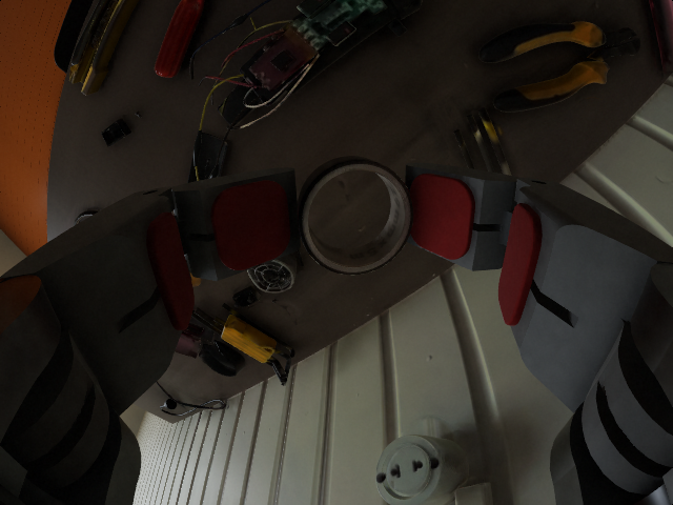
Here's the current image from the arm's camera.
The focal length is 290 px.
Between the surface at (105,203) and the tape roll at (370,253), the lens is nearest to the tape roll at (370,253).
The tape roll at (370,253) and the red screwdriver at (184,15) sit about 18.8 cm from each other.
The red screwdriver at (184,15) has a depth from the camera of 12.2 cm.
From the surface at (428,157) to the surface at (469,219) it is 12.2 cm.
The surface at (348,97) is more remote from the camera than the surface at (469,219) by 8.3 cm.
Of the two, the surface at (185,248) and the surface at (380,202), the farther is the surface at (380,202).
